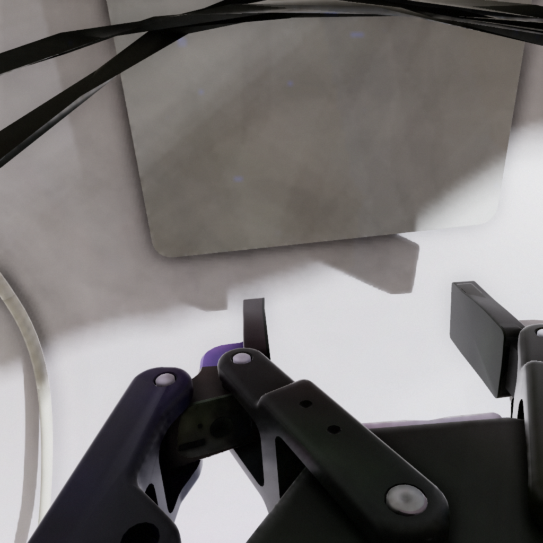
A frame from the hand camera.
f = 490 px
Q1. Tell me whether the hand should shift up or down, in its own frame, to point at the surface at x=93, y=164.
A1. up

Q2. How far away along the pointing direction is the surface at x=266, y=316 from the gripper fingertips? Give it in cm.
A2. 1.5 cm

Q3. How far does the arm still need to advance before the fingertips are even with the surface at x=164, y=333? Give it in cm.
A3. 1.4 cm

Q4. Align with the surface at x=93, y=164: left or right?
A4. left

